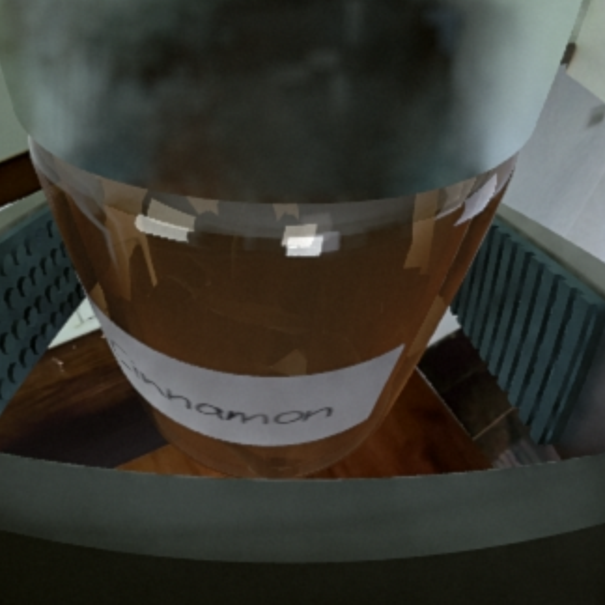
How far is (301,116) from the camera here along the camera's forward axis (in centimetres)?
3.1

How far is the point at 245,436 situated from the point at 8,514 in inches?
2.53

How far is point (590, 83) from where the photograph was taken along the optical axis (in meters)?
0.31

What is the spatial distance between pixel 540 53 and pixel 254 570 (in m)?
0.04

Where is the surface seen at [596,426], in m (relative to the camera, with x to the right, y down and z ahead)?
(0.036, 0.015, 0.049)

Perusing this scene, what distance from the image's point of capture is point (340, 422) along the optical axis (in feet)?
0.28

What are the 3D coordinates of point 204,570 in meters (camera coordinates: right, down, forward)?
(-0.004, 0.011, 0.017)

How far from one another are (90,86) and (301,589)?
0.04 m

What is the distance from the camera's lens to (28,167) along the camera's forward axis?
0.16 m

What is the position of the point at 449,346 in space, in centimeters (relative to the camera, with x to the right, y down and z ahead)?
(57.3, 17.3, 178.6)

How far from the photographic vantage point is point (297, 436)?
83 mm

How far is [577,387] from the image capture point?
0.173ft

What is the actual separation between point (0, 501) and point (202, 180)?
2.7 cm

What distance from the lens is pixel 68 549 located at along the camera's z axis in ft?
0.06

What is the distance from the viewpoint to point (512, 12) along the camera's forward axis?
2.8 centimetres

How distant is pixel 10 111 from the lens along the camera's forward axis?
172 mm

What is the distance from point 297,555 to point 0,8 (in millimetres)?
46

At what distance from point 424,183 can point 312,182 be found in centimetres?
1.0
